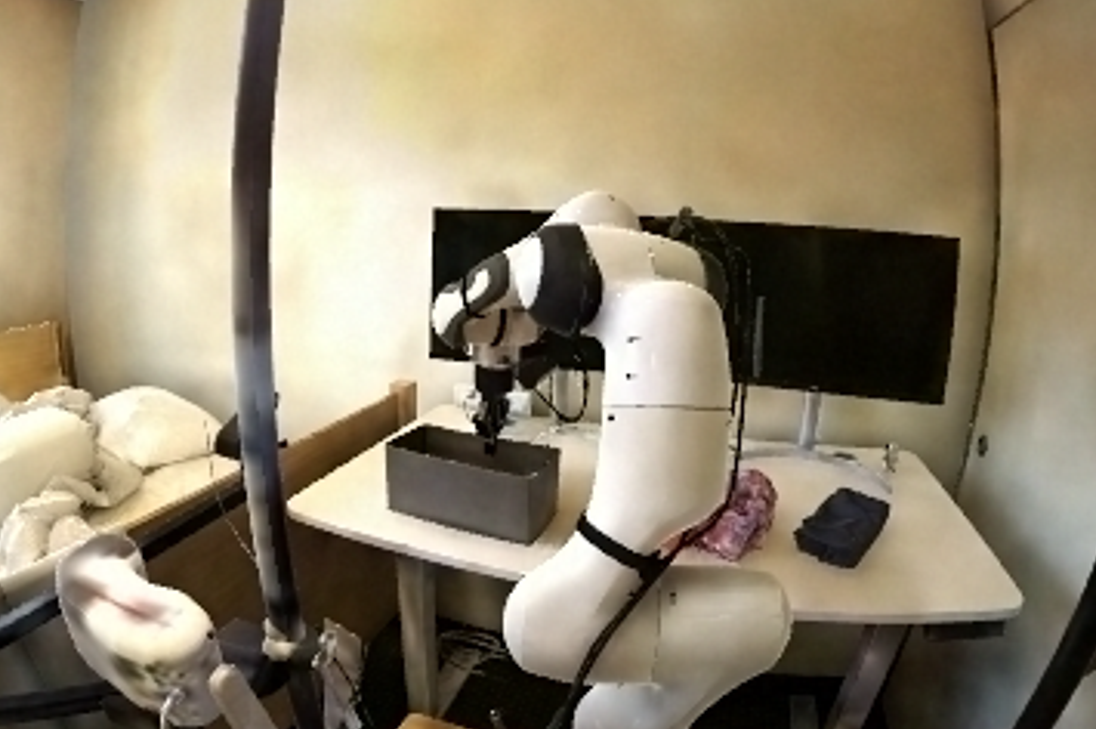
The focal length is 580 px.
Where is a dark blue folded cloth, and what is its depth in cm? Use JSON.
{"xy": [841, 514], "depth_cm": 90.5}
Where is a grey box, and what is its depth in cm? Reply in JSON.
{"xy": [514, 486], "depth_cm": 89.7}
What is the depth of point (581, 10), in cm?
140.8
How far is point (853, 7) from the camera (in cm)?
115.8
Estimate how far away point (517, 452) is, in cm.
104.7
